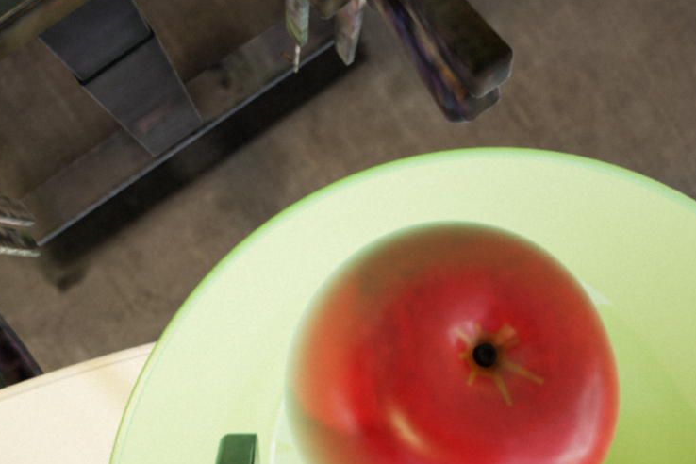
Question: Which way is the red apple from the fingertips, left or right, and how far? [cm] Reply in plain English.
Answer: 0.4 centimeters to the right or so.

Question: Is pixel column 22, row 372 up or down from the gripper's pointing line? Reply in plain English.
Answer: Go down.

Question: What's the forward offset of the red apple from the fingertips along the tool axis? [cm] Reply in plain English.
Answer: It's 0.6 centimeters.

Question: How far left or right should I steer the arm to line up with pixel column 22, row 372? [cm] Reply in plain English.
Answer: Should be 15.4 centimeters to the left.

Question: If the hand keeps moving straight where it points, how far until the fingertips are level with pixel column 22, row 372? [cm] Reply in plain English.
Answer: Around 18.1 centimeters forward.

